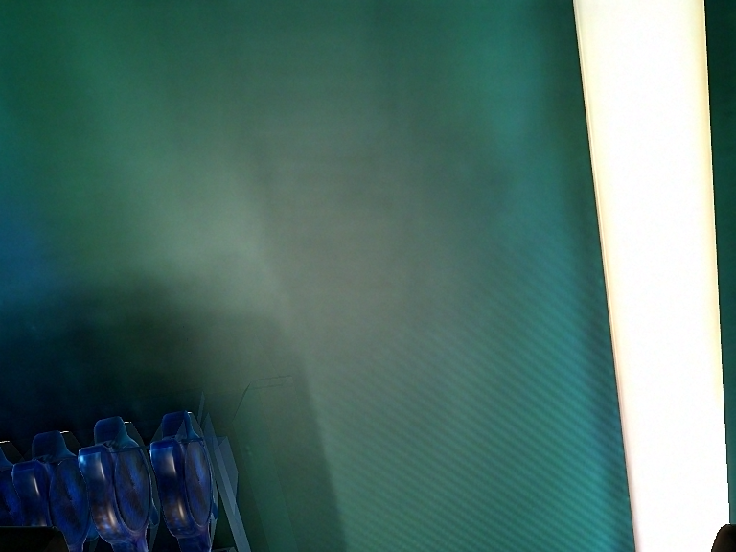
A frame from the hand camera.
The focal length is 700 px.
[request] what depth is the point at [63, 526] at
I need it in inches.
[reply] Approx. 8.7 inches
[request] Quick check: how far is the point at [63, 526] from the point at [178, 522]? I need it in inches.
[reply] Approx. 1.6 inches
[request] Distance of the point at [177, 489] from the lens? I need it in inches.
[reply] Approx. 8.3 inches
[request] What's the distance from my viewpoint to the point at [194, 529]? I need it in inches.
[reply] Approx. 8.5 inches
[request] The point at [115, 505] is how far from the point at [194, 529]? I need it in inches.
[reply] Approx. 1.0 inches
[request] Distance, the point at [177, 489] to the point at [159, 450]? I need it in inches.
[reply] Approx. 0.5 inches
